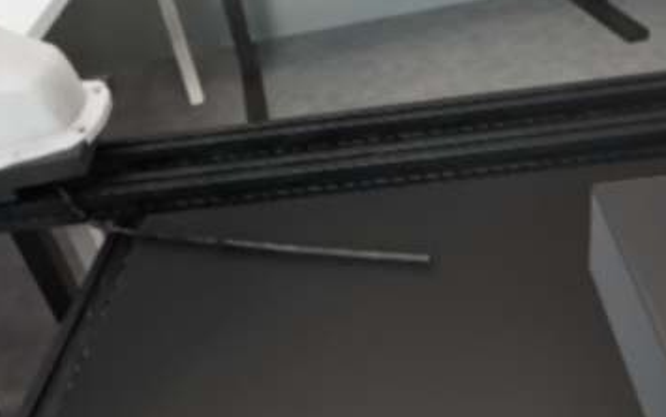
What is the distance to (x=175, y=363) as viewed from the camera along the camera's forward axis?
0.49 meters

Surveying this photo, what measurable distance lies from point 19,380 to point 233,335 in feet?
4.06

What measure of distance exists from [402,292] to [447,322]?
0.145 ft

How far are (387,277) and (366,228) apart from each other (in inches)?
2.48

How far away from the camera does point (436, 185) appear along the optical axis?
604mm

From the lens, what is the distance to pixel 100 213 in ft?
2.14

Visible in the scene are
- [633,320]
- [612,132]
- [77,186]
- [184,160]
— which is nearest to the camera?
[633,320]

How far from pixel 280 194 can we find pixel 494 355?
0.848ft

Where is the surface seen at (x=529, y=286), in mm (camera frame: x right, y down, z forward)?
(137, 54, 488)

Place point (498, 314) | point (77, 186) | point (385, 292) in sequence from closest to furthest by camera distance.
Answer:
point (498, 314), point (385, 292), point (77, 186)

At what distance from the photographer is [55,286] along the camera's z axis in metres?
1.11

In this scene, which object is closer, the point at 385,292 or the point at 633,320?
the point at 633,320

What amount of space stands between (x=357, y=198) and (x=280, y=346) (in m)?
0.17

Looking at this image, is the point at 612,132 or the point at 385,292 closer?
the point at 385,292

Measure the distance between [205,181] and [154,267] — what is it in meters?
0.09

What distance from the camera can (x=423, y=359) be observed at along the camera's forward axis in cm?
45.3

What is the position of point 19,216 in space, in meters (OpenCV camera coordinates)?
(-0.291, 0.007, 0.666)

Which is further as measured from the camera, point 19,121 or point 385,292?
point 19,121

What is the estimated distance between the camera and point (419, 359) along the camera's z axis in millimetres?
454

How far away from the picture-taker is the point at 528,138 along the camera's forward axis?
0.60m

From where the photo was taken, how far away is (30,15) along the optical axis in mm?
1099

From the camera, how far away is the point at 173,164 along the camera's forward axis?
0.70 metres

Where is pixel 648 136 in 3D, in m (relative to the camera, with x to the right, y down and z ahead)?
(0.261, -0.060, 0.575)
